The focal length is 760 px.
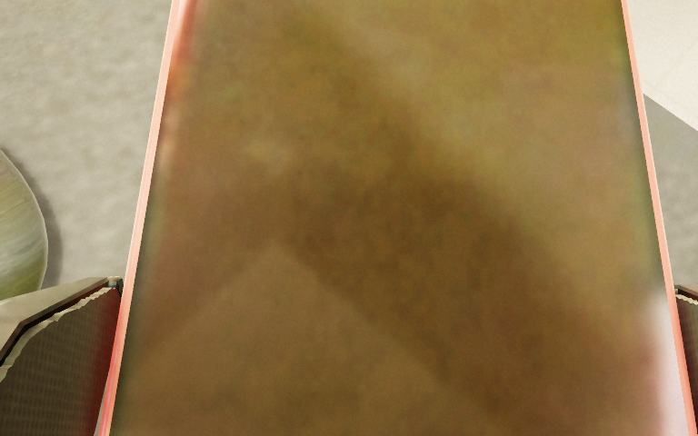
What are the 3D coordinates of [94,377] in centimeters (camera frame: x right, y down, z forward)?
(-3.3, 2.1, 9.8)

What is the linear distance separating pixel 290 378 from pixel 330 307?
0.01 meters

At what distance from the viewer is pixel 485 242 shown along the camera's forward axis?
105 millimetres

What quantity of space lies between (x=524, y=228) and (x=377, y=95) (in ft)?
0.10

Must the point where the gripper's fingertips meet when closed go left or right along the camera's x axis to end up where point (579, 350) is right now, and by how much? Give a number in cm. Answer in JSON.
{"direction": "right", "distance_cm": 2.3}

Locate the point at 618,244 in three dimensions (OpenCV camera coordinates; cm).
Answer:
(3.7, 0.4, 10.5)

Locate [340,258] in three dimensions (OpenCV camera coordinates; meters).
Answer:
(-0.001, 0.006, 0.104)

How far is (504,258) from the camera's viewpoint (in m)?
0.10

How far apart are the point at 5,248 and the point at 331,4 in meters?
0.08

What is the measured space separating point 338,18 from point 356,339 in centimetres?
5.3

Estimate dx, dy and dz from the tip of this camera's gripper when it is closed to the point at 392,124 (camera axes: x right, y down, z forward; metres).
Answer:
(0.000, -0.026, 0.002)

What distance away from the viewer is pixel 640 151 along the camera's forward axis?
111 millimetres

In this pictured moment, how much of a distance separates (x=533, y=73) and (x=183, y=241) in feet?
0.19

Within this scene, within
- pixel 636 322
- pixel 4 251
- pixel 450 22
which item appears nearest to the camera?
pixel 636 322

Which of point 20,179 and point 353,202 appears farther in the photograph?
point 20,179

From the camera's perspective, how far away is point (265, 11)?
0.12 meters

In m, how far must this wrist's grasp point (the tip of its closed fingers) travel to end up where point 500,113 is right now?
0.03

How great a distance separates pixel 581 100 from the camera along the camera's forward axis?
0.378ft

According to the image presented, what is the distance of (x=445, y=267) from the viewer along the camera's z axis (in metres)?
0.10

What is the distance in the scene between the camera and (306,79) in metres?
0.12

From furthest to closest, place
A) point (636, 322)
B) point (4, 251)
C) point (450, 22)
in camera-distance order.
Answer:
point (4, 251), point (450, 22), point (636, 322)

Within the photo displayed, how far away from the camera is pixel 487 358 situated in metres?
0.10

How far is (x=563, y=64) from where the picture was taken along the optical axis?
0.12 metres

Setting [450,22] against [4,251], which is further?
[4,251]

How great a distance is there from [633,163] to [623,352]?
29 mm
